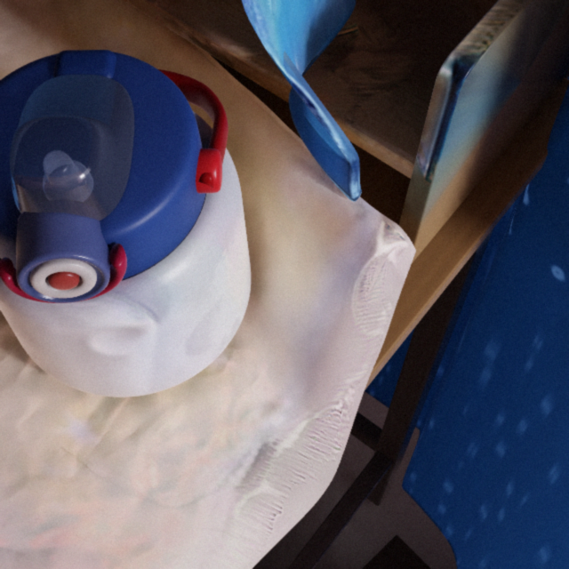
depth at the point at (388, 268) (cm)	44
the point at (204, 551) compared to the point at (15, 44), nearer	point at (204, 551)
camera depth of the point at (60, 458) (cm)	47
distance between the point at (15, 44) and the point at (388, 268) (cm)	27
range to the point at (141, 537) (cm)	45
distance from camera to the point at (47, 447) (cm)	47
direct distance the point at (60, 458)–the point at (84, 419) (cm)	2
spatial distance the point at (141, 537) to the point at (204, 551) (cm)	3
